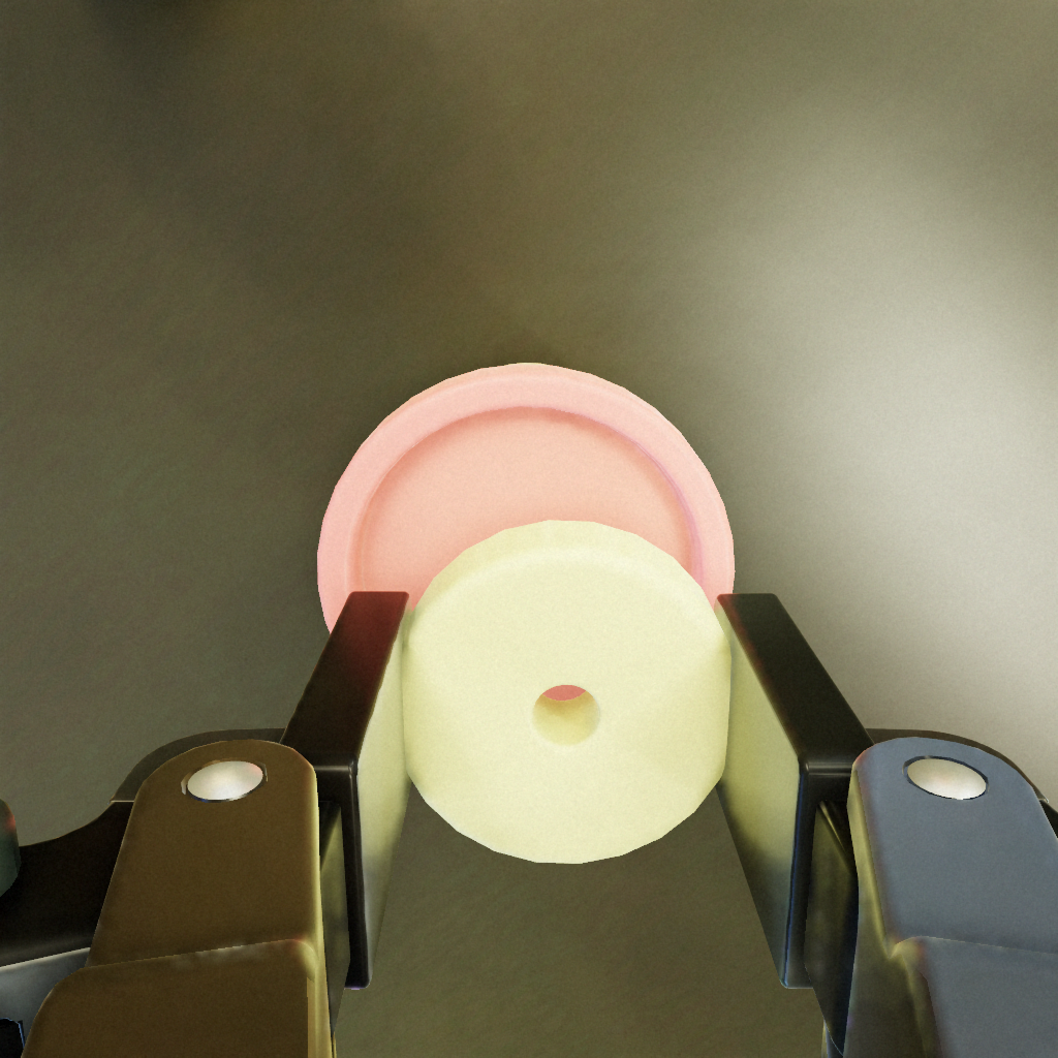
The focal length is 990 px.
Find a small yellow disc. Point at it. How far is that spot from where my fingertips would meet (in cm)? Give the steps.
Where the fingertips would meet: pixel (562, 671), depth ~ 11.4 cm
Small yellow disc: pixel (498, 600), depth ~ 9.9 cm
Ahead = object depth - fingertip depth = 9.9 - 11.4 = -1.5 cm
Right of the fingertips ~ -0.7 cm
Down from the fingertips ~ -0.9 cm
Distance = sqrt(ahead**2 + right**2 + down**2) = sqrt((-1.5)**2 + (-0.7)**2 + (-0.9)**2) = 1.9 cm
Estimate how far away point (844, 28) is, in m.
0.16
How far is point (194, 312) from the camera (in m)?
0.18
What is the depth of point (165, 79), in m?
0.16
